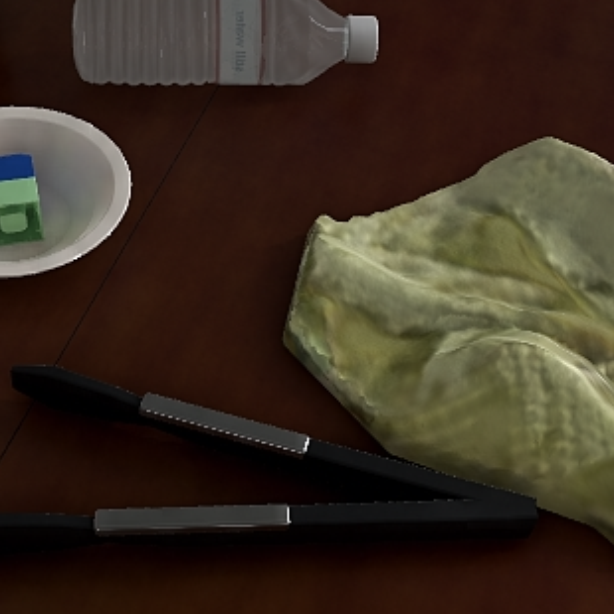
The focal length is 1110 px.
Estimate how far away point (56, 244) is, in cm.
63.3
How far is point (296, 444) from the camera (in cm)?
53.0
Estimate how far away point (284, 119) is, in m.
0.72
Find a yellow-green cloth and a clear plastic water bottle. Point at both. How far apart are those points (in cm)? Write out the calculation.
Yellow-green cloth: at (595, 278), depth ≈ 63.2 cm
Clear plastic water bottle: at (189, 48), depth ≈ 69.3 cm
Difference in the image plane ≈ 27.6 cm
Depth difference = 69.3 - 63.2 = 6.1 cm
Straight-line distance = sqrt(difference in the image plane^2 + depth difference^2) = sqrt(27.6^2 + 6.1^2) = 28.3 cm
